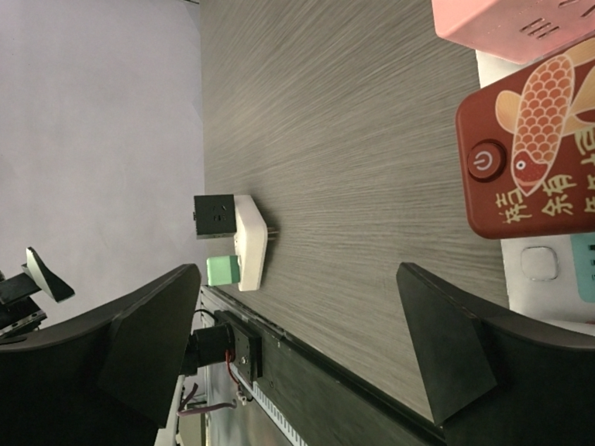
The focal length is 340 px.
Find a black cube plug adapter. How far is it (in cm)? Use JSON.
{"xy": [207, 222], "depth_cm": 50.1}
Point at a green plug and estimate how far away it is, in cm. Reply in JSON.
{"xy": [222, 276], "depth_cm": 50.2}
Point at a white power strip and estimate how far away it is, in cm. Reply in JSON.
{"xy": [248, 245], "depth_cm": 45.7}
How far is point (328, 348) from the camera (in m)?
0.38
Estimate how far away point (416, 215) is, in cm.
26.7
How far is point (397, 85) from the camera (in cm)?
28.0
